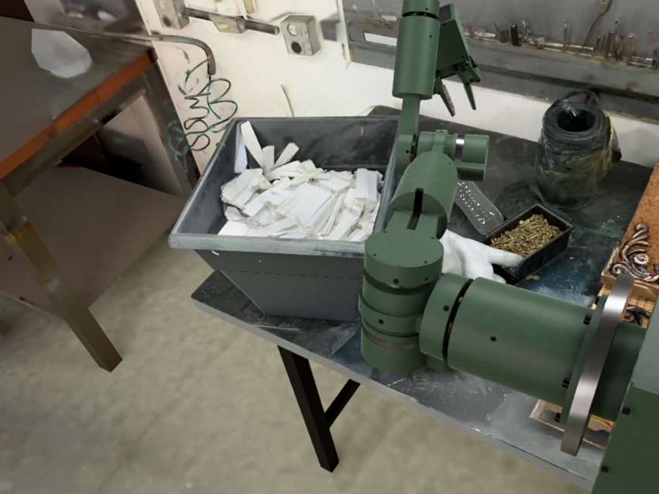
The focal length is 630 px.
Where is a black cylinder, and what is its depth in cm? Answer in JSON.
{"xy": [585, 160], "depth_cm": 132.3}
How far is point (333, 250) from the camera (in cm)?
104.1
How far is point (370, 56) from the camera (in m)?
1.733
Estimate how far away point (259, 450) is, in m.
2.269
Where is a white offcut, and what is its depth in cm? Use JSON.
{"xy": [312, 206], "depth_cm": 122.3}
